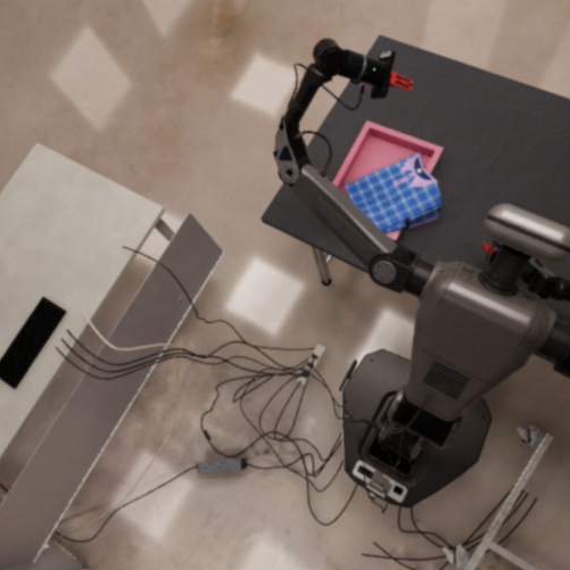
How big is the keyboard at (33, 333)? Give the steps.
True span ≈ 35.9 cm
Edges: (3, 381), (54, 303)
Span in pixels = √((54 − 3)² + (381 − 303)²) = 93 px
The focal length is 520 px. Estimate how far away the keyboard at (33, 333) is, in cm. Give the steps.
Depth = focal length × true span ÷ span in pixels = 520 × 35.9 ÷ 93 = 200.7 cm
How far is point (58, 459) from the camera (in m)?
2.051
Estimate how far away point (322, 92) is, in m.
3.106
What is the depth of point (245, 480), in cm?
255.7
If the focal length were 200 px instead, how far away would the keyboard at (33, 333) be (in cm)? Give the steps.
Depth = focal length × true span ÷ span in pixels = 200 × 35.9 ÷ 93 = 77.2 cm
